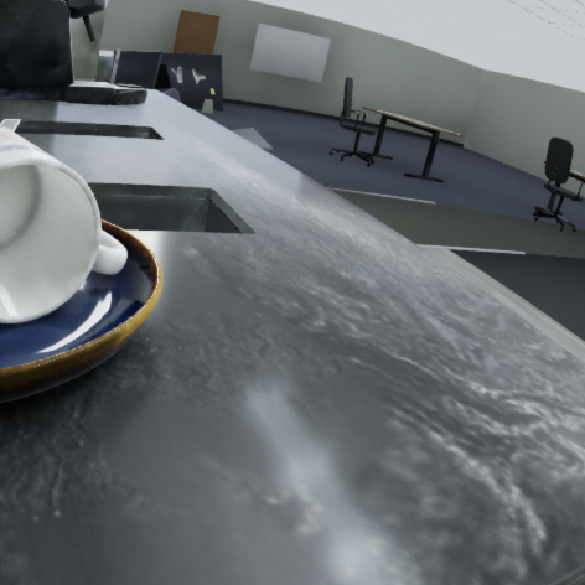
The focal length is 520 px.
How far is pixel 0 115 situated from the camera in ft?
2.81

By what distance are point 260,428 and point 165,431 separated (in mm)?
41

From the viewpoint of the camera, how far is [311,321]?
1.055 feet

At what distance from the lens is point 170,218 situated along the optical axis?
1.875 feet

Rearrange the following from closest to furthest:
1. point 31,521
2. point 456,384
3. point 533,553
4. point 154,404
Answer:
point 31,521, point 533,553, point 154,404, point 456,384

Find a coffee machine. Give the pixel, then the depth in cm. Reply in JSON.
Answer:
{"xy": [43, 42], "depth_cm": 105.8}

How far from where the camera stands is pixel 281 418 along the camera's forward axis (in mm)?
228

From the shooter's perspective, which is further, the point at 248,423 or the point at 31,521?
the point at 248,423

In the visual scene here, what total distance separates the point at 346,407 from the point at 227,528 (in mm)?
97

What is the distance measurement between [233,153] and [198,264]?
0.49m

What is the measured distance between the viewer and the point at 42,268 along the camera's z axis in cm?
26.6

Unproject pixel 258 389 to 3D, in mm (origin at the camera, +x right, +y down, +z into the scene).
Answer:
(-16, 46, 245)

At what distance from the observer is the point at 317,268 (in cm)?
40.8

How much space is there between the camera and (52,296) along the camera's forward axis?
246 mm

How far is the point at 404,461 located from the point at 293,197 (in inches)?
17.13

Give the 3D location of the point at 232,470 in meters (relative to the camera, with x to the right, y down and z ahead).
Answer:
(-0.023, 0.068, 0.192)

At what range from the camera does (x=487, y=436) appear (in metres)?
0.24

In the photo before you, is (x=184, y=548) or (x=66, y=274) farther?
(x=66, y=274)
